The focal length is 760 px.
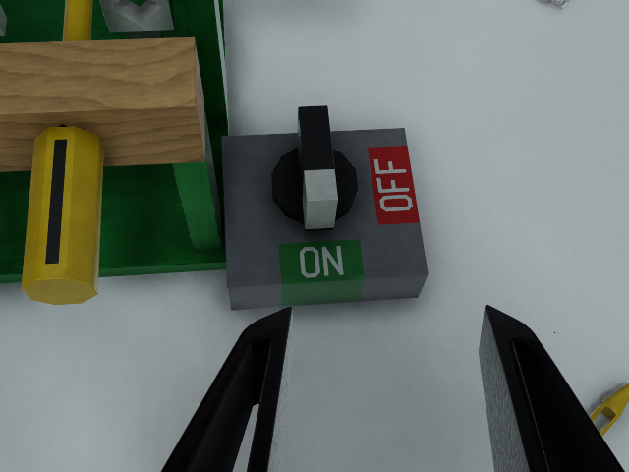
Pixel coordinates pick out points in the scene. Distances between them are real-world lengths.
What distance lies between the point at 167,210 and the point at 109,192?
0.023 metres

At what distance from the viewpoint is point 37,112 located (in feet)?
0.614

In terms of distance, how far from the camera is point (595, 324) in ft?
0.900

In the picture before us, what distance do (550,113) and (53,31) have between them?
0.208 m

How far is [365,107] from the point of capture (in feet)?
1.026

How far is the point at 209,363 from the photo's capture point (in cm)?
26.3

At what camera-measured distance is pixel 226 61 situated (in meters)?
0.320

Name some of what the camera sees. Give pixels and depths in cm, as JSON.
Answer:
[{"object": "yellow rod", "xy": [67, 270], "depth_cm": 17.6}]

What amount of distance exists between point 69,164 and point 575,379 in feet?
0.604

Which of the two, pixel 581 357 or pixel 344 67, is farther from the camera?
pixel 344 67

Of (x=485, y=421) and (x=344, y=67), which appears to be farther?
(x=344, y=67)

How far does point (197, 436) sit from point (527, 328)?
0.052 m

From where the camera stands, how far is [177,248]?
0.272 metres

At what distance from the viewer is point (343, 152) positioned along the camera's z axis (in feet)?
0.906

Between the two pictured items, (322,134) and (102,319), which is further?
(102,319)

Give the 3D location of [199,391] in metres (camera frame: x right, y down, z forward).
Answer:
(-0.039, 0.053, 0.258)

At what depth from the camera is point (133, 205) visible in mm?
279

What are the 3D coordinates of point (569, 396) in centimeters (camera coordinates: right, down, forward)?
(3.3, 2.1, 9.8)
